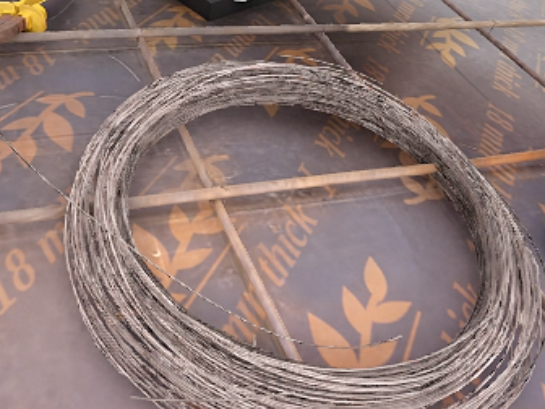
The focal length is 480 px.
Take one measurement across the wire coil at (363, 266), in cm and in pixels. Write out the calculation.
True span: about 41.0 cm
Edges: (70, 279), (541, 259)
Span in pixels = sqrt((541 - 70)^2 + (279 - 259)^2) = 471 px
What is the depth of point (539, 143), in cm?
62.5
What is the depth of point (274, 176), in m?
0.520
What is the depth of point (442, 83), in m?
0.688
